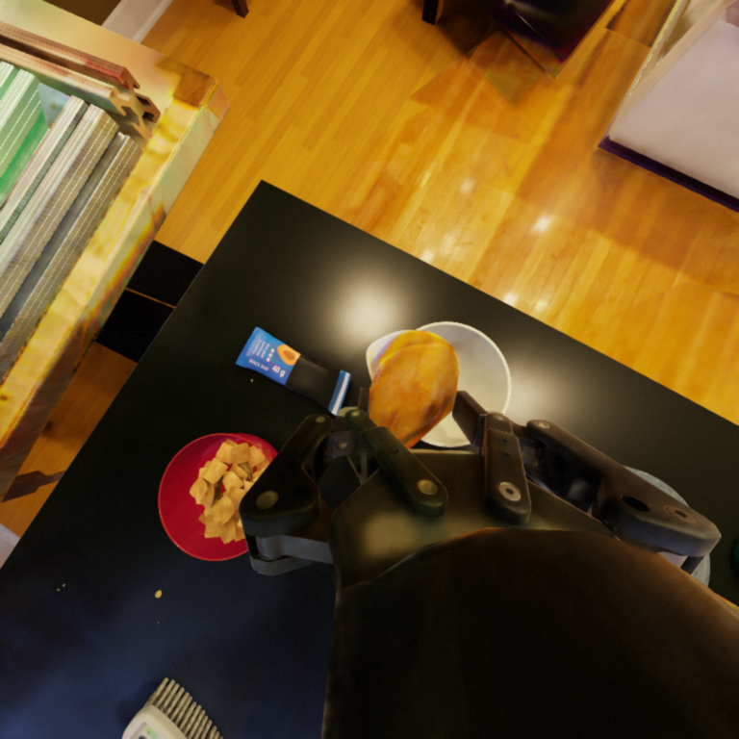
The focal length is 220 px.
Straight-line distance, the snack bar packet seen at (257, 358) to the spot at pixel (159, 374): 5 inches.
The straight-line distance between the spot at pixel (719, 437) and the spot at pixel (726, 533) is 4 inches.
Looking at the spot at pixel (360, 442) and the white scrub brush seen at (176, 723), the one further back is the white scrub brush seen at (176, 723).
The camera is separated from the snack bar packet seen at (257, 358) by 10 inches.
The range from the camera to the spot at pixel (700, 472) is 10 inches.
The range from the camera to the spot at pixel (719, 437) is 10 inches.
